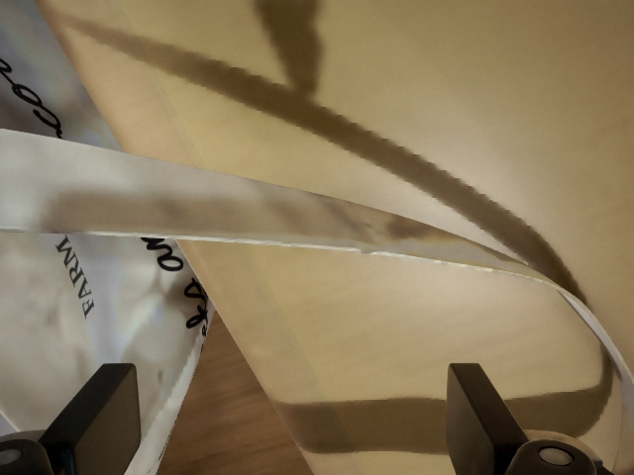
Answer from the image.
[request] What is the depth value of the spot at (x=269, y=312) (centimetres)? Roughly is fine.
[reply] about 25 cm
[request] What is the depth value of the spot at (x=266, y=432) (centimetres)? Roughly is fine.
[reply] about 134 cm
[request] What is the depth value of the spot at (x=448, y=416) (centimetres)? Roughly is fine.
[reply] about 14 cm
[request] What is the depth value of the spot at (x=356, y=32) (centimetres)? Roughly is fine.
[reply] about 20 cm
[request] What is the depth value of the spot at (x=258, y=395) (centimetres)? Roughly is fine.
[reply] about 129 cm
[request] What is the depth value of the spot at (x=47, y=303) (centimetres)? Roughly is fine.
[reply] about 23 cm
